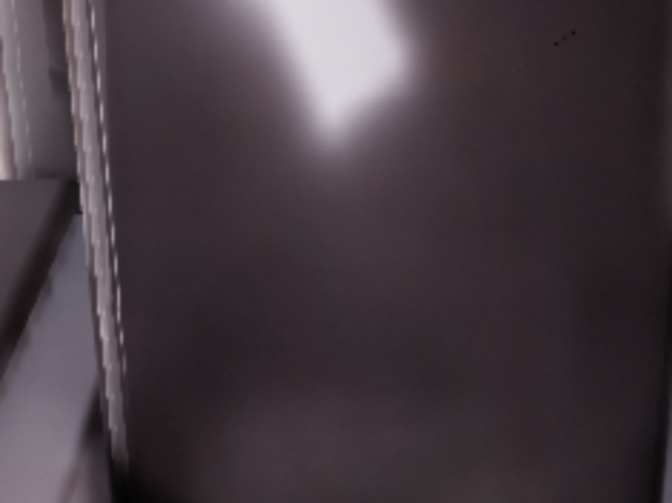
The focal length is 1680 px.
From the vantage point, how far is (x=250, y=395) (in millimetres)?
44

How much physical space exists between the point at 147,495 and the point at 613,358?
0.013 meters

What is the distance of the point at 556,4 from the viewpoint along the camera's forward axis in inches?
1.55

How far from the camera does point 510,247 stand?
42 mm

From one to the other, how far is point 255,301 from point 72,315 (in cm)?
1.1

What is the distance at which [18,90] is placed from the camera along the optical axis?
0.063 meters

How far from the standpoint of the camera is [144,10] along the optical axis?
40 millimetres

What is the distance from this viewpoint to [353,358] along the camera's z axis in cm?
4.3

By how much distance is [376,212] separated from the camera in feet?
0.136

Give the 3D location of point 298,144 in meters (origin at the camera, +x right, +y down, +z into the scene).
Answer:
(-0.001, -0.003, 0.041)

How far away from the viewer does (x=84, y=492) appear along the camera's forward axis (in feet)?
0.142

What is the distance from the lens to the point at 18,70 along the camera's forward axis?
0.063 meters

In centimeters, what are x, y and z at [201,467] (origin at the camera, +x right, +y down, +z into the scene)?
(-0.4, 0.6, 4.5)

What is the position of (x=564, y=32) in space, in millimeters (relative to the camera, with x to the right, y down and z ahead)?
(5, -5, 40)

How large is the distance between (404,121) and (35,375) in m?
0.014
